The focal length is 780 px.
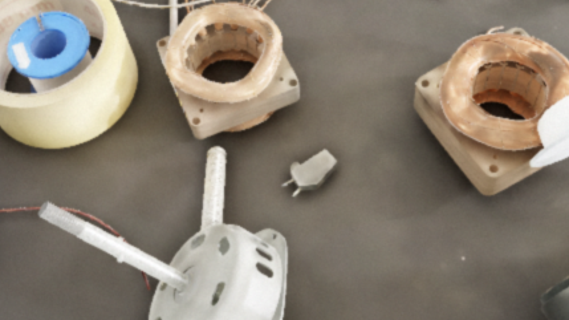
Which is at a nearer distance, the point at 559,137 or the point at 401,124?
the point at 559,137

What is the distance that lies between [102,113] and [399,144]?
0.183 meters

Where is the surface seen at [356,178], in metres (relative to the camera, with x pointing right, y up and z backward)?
(0.043, -0.011, -0.468)

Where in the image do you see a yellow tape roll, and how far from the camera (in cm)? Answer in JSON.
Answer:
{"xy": [37, 124], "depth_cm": 46.3}

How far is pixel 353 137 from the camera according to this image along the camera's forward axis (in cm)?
48.2

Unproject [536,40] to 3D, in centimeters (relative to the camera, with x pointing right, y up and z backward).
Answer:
(14.4, 6.8, -44.3)

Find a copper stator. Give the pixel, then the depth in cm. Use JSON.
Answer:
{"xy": [495, 71], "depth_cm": 45.9}

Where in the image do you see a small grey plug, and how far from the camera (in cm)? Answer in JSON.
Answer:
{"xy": [309, 177], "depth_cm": 46.2}

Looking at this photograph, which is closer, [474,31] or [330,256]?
[330,256]

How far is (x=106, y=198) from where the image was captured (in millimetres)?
472

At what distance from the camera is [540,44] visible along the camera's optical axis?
44.2 centimetres

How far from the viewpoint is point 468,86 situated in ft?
1.425

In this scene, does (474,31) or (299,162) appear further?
(474,31)

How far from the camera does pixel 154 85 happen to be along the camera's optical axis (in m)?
0.509

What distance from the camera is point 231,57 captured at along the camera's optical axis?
51.1 cm

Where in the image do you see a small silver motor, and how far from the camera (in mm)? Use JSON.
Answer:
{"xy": [191, 296], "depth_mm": 382}

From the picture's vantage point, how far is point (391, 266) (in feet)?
1.449

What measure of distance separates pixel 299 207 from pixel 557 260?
149 millimetres

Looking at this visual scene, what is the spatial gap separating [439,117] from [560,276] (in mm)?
110

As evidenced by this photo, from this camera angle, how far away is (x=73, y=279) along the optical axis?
0.449 meters

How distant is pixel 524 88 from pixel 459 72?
0.171 ft
